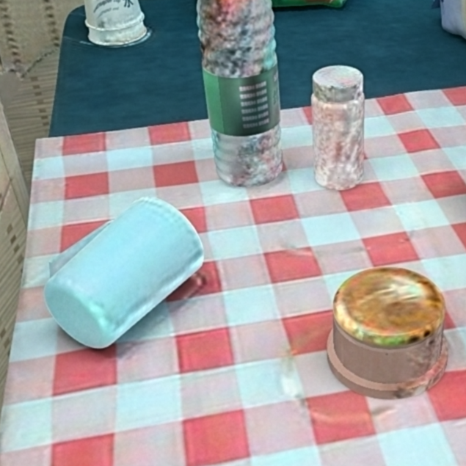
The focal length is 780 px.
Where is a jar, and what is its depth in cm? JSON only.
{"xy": [396, 381], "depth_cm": 51.7}
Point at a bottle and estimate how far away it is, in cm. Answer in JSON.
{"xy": [236, 124], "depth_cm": 67.9}
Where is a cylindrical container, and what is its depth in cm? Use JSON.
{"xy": [338, 139], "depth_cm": 68.2}
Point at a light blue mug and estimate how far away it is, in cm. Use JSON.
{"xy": [95, 296], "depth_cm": 52.9}
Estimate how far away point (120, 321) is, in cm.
54.4
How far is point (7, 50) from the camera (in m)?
1.197
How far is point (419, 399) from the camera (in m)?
0.521
